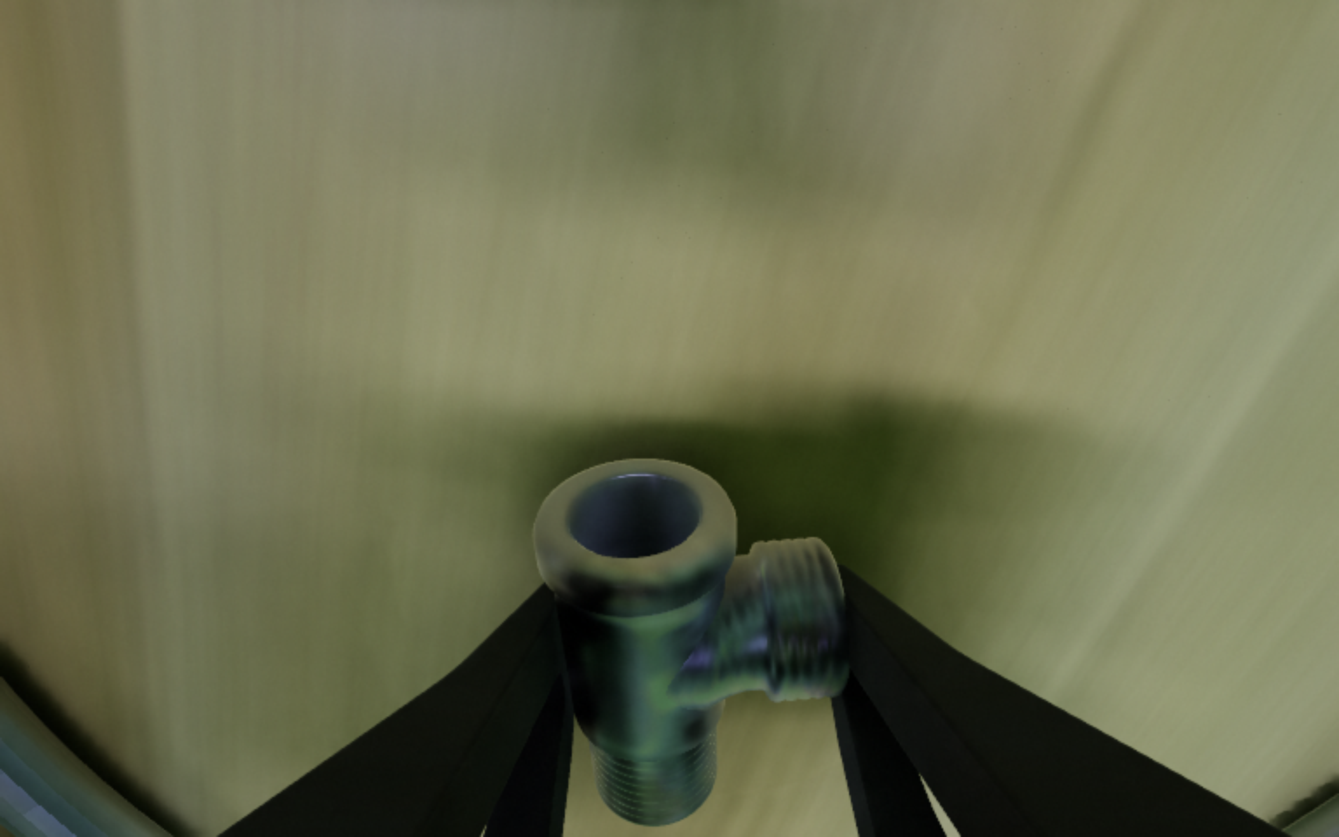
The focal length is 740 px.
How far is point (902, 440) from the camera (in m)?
0.123
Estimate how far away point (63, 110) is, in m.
0.099
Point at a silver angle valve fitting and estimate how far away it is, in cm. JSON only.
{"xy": [645, 607], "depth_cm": 8.6}
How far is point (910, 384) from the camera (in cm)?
11.9
